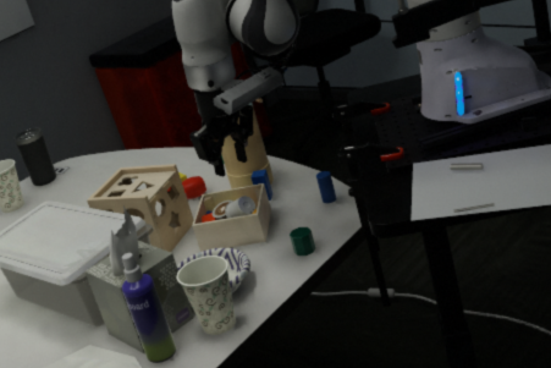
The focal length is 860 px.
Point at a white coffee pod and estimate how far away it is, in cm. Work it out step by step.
Pixel: (246, 209)
Edge pixels: (224, 209), (255, 203)
Size in the image = sqrt((255 - 224)^2 + (209 - 203)^2) = 32 px
Actual size: about 6.2 cm
Distance from the camera = focal length * actual size / size in the image = 860 * 6.2 / 32 = 166.6 cm
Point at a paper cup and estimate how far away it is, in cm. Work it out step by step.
Pixel: (218, 302)
Edge pixels: (200, 258), (211, 334)
Size in the image = sqrt((211 - 200)^2 + (334 - 258)^2) = 77 px
Actual size: about 12.7 cm
Distance from the camera = focal length * actual size / size in the image = 860 * 12.7 / 77 = 141.8 cm
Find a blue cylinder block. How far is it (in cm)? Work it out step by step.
Pixel: (329, 191)
Edge pixels: (322, 171), (330, 202)
Size in the image = sqrt((330 - 322)^2 + (202 - 171)^2) = 32 px
Actual size: about 6.5 cm
Distance from the camera = focal length * actual size / size in the image = 860 * 6.5 / 32 = 174.7 cm
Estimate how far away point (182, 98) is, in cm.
357.2
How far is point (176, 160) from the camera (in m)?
2.15
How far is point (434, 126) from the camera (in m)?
1.53
